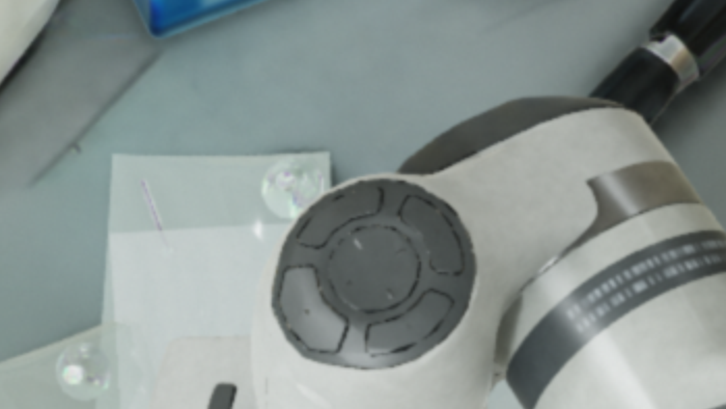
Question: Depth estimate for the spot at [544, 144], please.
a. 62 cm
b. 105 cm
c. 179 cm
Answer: b

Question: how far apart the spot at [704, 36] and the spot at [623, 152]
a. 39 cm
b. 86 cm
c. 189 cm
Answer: a

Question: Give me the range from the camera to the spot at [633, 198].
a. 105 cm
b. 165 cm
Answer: a

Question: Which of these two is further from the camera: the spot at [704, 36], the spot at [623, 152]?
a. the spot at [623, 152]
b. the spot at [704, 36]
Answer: b

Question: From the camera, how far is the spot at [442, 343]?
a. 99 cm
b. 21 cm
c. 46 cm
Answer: a

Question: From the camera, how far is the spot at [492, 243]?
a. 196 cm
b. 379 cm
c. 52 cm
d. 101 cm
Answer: d

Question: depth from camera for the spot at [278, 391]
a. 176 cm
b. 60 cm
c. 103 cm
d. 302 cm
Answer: c

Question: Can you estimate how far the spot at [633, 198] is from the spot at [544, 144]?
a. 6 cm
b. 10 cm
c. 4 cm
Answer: c

